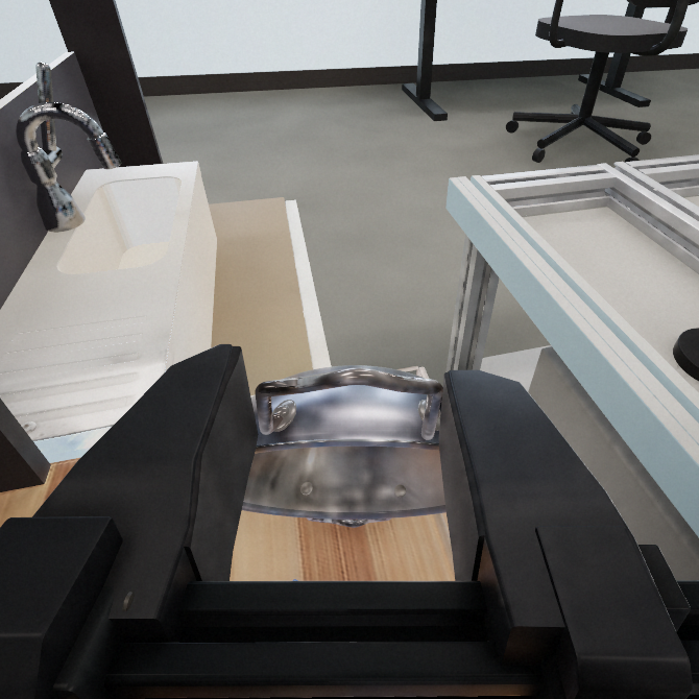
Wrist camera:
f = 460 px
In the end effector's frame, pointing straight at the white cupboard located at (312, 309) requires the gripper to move down.
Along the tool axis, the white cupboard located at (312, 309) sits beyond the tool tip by 33.0 centimetres.
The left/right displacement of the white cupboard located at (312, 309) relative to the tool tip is 6.5 centimetres to the left.
